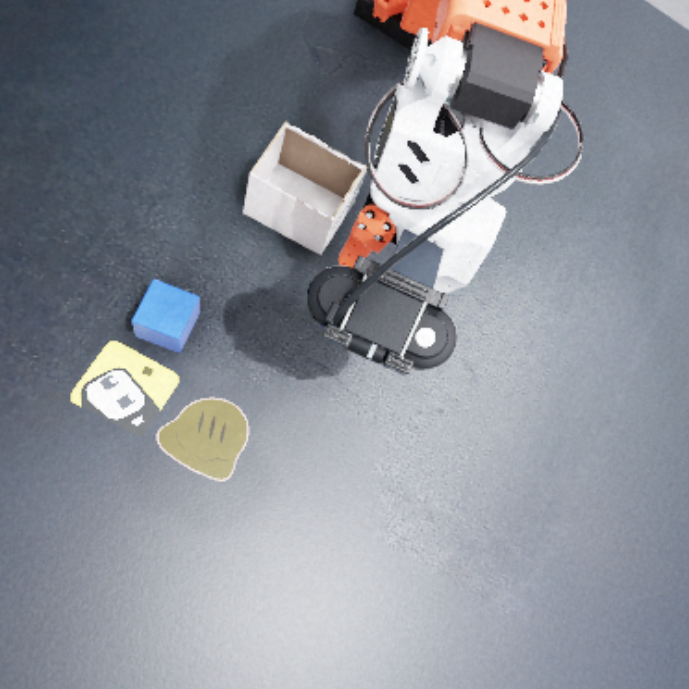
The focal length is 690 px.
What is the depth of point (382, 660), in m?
0.418
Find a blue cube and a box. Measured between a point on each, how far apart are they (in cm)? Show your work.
Blue cube: pixel (171, 325), depth ~ 40.9 cm
Box: pixel (306, 176), depth ~ 49.6 cm
Offset in the image plane ~ 12.6 cm
Depth offset = 49.6 - 40.9 = 8.7 cm
Distance = sqrt(offset in the image plane**2 + depth offset**2) = sqrt(12.6**2 + 8.7**2) = 15.3 cm
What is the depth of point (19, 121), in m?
0.445
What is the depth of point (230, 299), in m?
0.455
